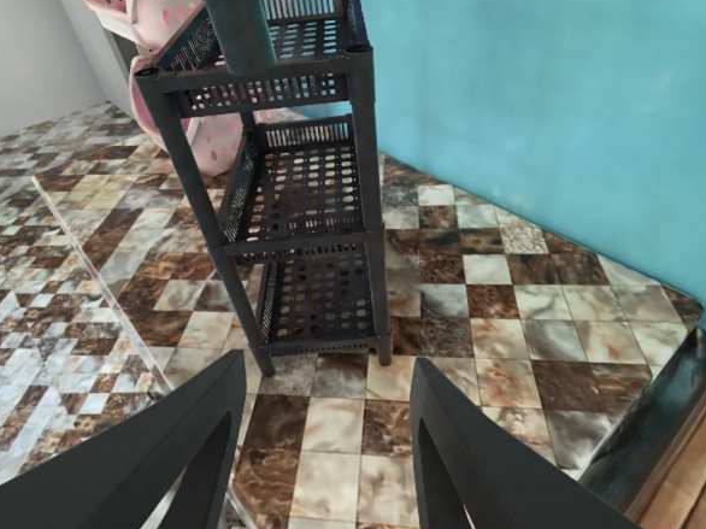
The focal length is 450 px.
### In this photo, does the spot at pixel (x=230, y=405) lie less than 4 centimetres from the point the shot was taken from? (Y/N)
N

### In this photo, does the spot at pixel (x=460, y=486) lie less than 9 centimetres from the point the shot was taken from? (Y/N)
Y

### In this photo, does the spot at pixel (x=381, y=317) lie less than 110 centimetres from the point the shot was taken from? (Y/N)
Y

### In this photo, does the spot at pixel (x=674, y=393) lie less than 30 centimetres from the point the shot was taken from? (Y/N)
N

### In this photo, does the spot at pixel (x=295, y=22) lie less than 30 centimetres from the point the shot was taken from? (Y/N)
N

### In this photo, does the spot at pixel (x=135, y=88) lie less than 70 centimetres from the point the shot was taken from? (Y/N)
N

